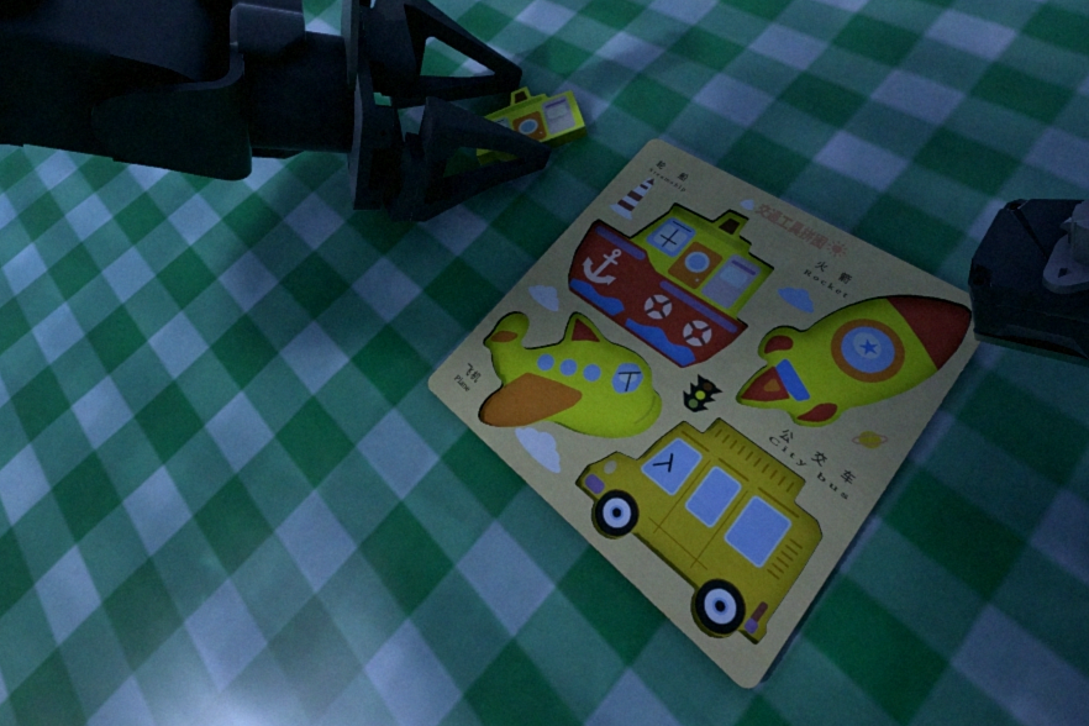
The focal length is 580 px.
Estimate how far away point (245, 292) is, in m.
0.333
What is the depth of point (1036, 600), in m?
0.195
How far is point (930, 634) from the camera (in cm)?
19.7
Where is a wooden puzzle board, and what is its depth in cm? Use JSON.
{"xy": [620, 398], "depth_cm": 25.5}
